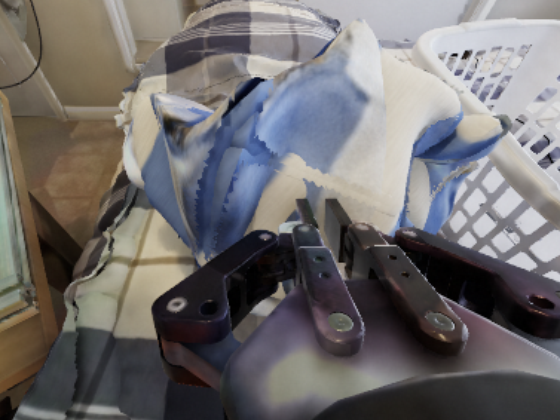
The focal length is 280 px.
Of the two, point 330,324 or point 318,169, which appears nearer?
point 330,324

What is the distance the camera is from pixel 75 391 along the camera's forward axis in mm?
241

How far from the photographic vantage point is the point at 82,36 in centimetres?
123.6

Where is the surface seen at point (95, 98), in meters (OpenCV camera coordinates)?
(-1.106, -0.672, 1.506)

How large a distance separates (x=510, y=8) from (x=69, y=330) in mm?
2106

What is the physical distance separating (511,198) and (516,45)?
0.311m

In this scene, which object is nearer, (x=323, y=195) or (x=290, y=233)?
(x=290, y=233)

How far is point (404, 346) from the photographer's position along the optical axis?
0.075m

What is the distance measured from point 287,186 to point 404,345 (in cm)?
10.7

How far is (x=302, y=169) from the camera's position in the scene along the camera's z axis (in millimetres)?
164

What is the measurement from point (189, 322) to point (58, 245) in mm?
620

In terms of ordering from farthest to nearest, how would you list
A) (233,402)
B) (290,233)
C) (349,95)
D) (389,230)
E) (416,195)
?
(416,195), (389,230), (349,95), (290,233), (233,402)

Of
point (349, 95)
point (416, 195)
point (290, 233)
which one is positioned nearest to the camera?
point (290, 233)

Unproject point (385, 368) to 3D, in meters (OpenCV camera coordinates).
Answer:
(0.023, 0.036, 0.069)

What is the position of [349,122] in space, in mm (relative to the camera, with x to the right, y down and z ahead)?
(38, -52, 160)

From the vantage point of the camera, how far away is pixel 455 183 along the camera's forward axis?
308 millimetres

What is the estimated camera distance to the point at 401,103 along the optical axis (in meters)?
0.175

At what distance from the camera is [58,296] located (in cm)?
100.5

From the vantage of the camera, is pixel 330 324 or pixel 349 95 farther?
pixel 349 95

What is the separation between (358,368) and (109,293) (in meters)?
0.309

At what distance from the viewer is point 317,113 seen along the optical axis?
15.6 cm

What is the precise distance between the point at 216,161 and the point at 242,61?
0.338 meters

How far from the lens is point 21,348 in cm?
28.8
